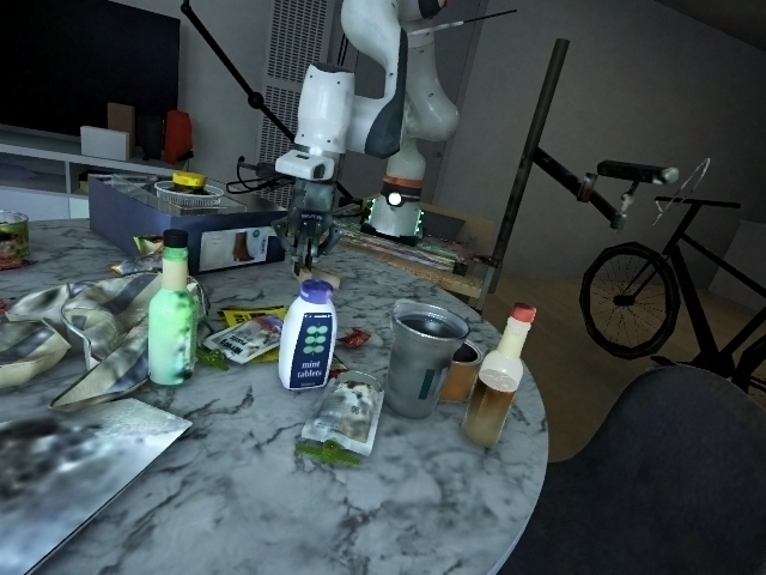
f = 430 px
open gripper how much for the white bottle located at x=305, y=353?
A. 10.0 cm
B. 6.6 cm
B. 6.6 cm
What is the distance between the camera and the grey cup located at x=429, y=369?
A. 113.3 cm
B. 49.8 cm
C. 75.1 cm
B. 49.8 cm
